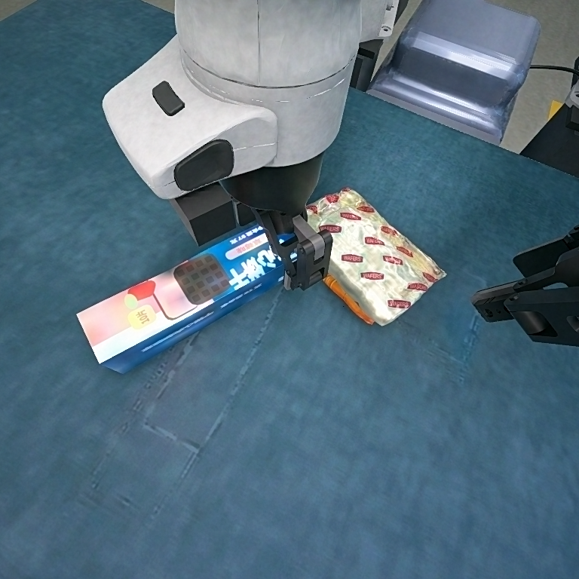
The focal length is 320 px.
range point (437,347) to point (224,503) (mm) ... 257
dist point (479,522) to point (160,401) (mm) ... 305
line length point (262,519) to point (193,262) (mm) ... 236
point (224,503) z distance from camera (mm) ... 277
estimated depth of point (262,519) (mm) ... 274
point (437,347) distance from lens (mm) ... 347
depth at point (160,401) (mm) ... 307
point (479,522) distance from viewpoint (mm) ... 283
